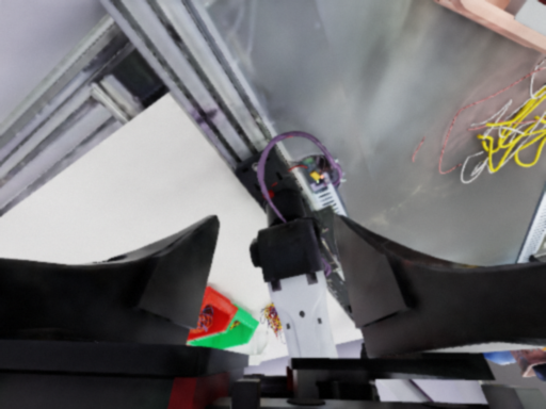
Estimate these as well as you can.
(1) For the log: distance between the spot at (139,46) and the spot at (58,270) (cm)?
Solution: About 28.6 centimeters.
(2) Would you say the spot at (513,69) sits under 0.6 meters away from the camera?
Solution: yes
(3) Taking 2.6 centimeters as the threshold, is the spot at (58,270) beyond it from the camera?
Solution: yes
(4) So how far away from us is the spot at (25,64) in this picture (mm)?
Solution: Its depth is about 229 millimeters.
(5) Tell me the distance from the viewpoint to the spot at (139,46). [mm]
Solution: About 235 millimeters.
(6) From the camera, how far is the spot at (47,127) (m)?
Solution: About 0.302 meters from the camera.
